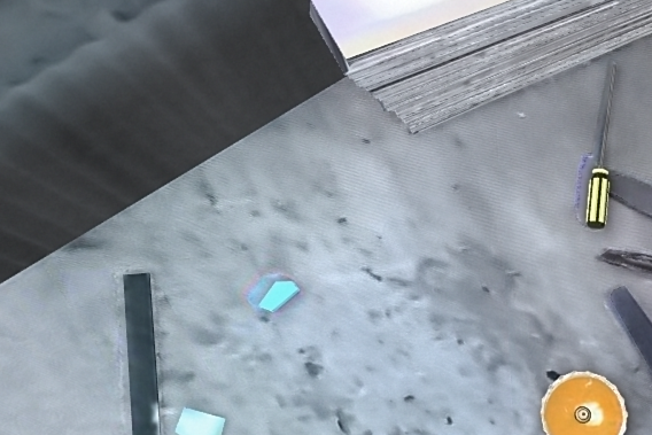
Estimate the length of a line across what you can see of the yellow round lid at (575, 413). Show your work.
Real span ≈ 10.1 cm
Edges: (540, 411), (626, 417)
Span in pixels = sqrt((626 - 540)^2 + (417 - 411)^2) = 86 px
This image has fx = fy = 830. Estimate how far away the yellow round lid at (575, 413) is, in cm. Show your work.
Depth = focal length * real span / span in pixels = 830 * 10.1 / 86 = 97.5 cm
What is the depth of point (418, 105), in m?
1.094
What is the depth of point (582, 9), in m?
1.042
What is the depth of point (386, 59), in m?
1.001
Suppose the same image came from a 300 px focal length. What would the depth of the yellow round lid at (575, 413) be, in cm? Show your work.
Depth = focal length * real span / span in pixels = 300 * 10.1 / 86 = 35.2 cm
